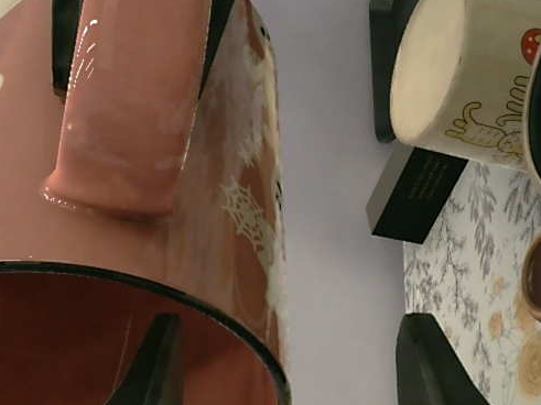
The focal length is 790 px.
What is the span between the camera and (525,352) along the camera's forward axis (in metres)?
0.500

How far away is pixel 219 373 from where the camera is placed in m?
0.192

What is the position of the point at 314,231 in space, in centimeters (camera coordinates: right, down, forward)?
(4.0, 2.7, 71.9)

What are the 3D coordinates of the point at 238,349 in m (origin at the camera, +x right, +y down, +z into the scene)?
(-0.008, 0.036, 0.191)

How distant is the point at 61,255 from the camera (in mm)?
122

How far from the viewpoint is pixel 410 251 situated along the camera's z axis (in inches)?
27.86

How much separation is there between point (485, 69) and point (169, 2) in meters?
0.337

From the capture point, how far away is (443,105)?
16.73 inches

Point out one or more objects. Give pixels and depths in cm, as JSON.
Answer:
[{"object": "long box", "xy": [414, 198], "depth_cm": 65.1}]

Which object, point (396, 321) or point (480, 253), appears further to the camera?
point (396, 321)

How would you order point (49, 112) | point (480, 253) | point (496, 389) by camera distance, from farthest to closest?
1. point (480, 253)
2. point (496, 389)
3. point (49, 112)

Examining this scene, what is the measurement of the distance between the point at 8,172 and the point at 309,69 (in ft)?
2.292

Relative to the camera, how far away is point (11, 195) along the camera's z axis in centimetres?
13.1

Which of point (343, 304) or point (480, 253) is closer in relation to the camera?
point (480, 253)

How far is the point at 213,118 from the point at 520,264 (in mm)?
409

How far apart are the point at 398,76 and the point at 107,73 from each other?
16.48 inches

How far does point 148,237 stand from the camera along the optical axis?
13.0 centimetres

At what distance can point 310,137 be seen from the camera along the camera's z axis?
0.773 metres
